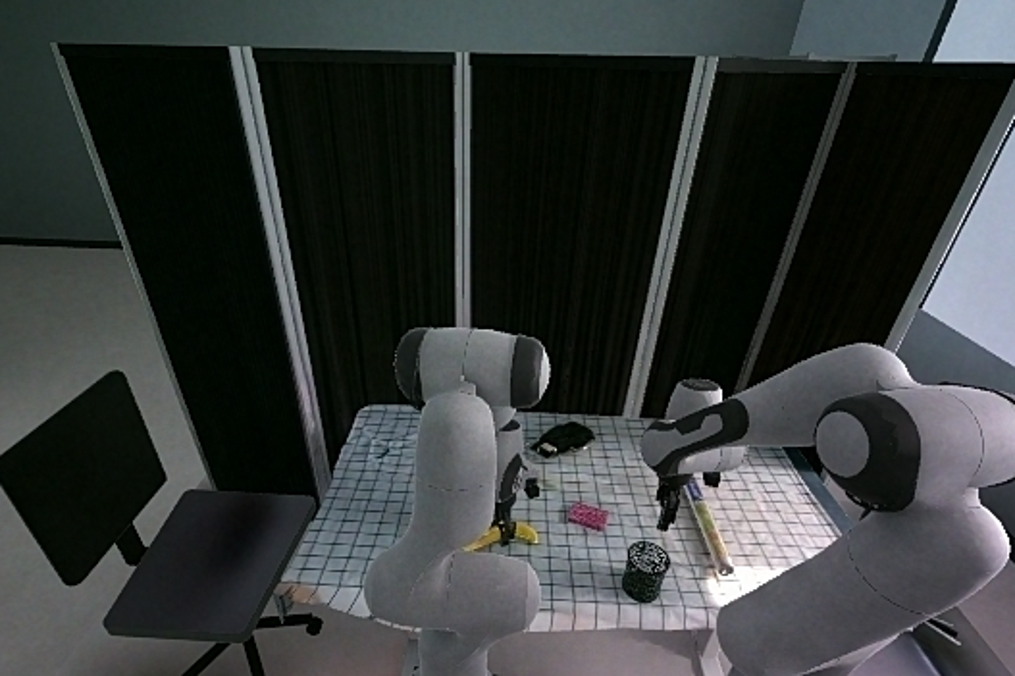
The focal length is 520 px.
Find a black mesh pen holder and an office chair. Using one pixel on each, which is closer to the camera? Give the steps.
Black mesh pen holder: at (644, 590), depth: about 116.5 cm
Office chair: at (68, 513), depth: about 128.4 cm
Depths: 116.5 < 128.4
Answer: black mesh pen holder
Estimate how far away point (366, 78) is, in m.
1.441
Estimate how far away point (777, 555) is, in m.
1.258
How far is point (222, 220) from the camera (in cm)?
156.8
